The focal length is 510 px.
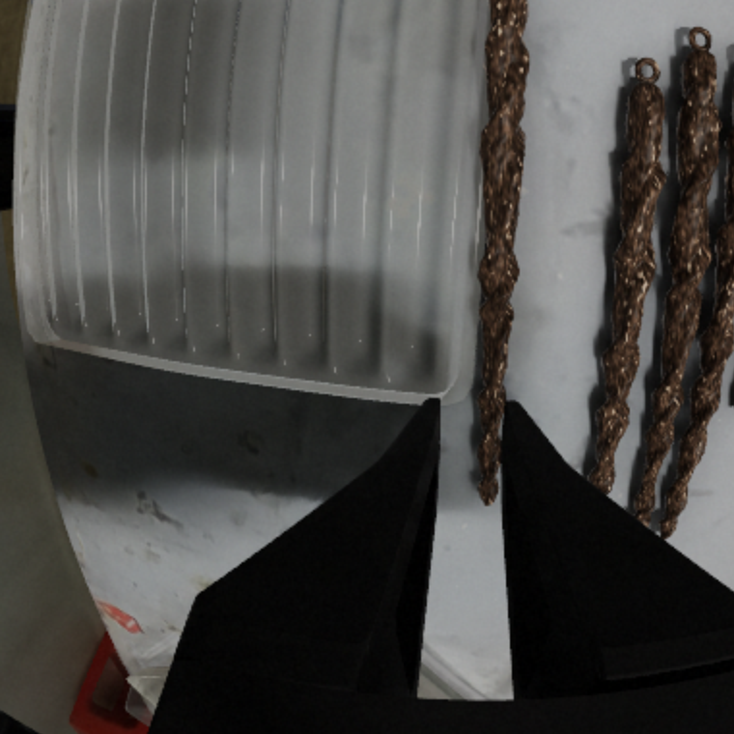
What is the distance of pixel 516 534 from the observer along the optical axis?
0.098 m

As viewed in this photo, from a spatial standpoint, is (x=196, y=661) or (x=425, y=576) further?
(x=425, y=576)

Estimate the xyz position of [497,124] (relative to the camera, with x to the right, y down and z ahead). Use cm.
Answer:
(2.9, -5.6, 10.7)

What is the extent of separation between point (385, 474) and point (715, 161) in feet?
0.350

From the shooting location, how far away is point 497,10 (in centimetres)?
9.7

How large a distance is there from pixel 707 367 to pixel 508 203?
75 mm

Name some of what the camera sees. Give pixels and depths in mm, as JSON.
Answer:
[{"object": "brown twisted stick", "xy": [648, 97], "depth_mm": 96}, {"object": "clear plastic case tray", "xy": [315, 76], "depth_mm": 112}]

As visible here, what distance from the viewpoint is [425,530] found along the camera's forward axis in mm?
101

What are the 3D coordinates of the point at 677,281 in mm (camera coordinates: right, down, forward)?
(80, -20, 115)

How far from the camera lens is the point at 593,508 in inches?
2.53

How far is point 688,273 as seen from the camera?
0.111 m

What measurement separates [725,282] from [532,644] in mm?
102

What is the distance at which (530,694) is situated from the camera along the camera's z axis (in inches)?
2.76

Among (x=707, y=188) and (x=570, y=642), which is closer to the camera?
(x=570, y=642)

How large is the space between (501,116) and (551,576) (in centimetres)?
9.8

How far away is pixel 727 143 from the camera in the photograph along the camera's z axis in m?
0.100

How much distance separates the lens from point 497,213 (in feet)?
0.384

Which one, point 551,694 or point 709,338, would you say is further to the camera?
point 709,338
